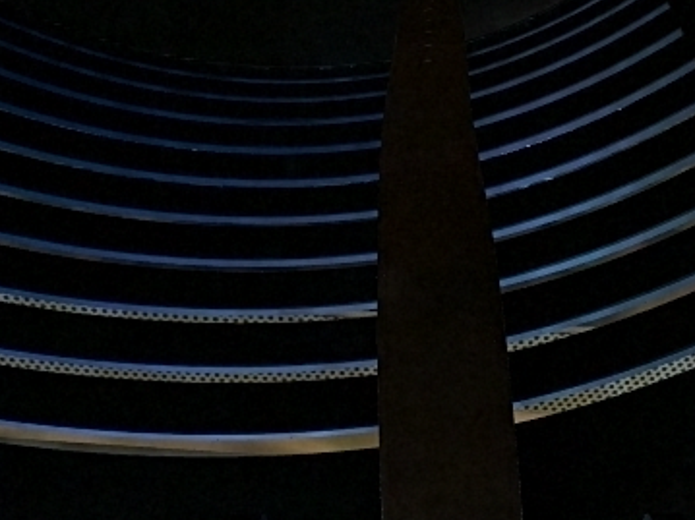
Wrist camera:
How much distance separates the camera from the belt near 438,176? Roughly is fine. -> 31cm
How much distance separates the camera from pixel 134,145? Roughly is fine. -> 38cm
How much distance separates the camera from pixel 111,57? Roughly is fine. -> 45cm
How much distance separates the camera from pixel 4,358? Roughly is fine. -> 55cm
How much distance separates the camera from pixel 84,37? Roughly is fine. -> 46cm
